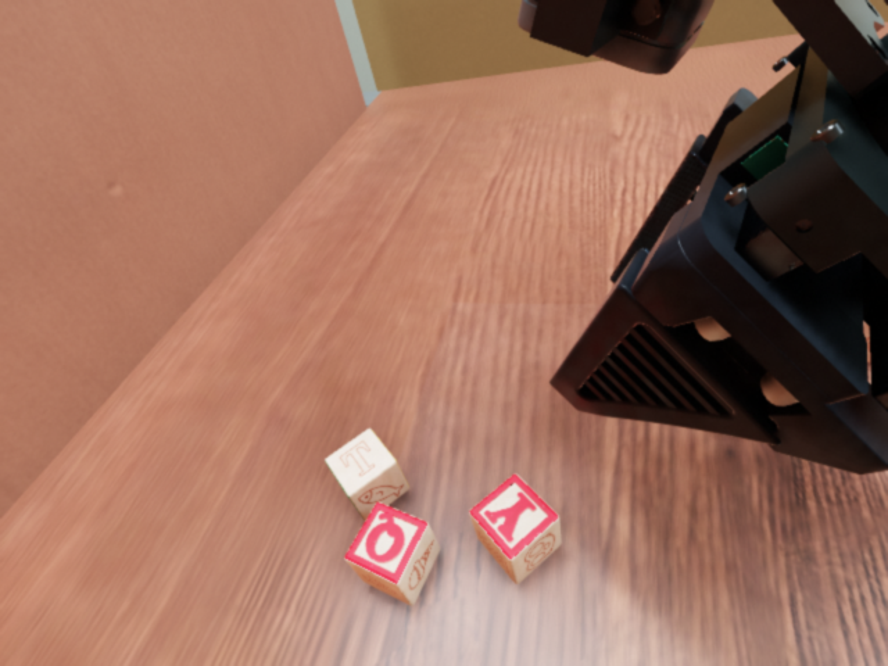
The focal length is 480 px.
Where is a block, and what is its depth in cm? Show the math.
Pixel: (527, 543)
Endpoints: (489, 493), (545, 559)
Apparent size = sqrt((545 - 489)**2 + (559 - 493)**2) = 87 px
Real size ~ 4.0 cm
Depth = focal length * real size / apparent size = 480 * 4.0 / 87 = 22.1 cm
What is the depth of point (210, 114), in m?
0.473
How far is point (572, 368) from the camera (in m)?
0.147
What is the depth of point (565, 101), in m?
0.634
